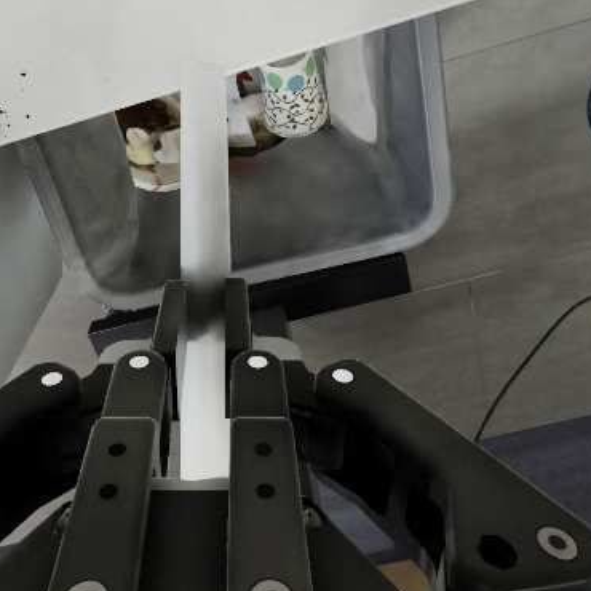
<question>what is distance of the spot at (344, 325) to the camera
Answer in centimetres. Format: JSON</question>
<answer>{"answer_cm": 132.5}</answer>
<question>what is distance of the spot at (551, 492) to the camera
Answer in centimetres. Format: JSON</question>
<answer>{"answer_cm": 166.1}</answer>
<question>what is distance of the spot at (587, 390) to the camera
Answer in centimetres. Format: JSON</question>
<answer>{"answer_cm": 149.0}</answer>
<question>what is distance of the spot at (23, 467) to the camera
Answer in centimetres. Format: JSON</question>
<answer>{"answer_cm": 13.1}</answer>
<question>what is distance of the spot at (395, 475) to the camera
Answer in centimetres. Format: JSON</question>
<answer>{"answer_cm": 12.2}</answer>
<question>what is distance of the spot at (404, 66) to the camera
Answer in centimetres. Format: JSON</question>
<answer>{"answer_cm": 54.3}</answer>
